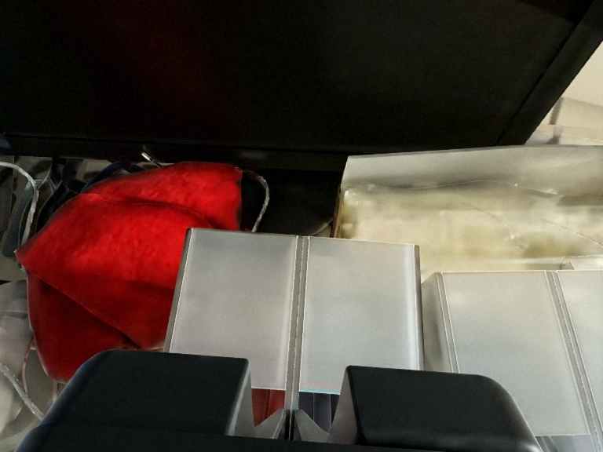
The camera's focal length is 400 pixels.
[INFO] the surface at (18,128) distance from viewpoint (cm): 31.2
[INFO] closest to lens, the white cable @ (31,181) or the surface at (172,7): surface at (172,7)
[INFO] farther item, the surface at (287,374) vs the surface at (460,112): surface at (460,112)
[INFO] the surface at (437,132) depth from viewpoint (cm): 31.4
